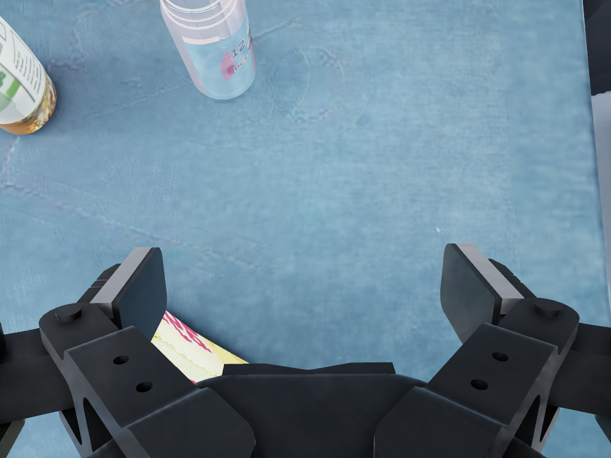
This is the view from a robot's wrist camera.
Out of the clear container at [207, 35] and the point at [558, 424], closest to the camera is the clear container at [207, 35].
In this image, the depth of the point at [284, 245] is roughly 37.5 centimeters.
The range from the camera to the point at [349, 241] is 37.6 centimeters.
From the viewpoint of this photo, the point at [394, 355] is 36.2 centimeters away.
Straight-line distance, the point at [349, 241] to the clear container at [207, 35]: 18.0 centimeters.
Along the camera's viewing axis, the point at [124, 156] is 38.6 centimeters out.
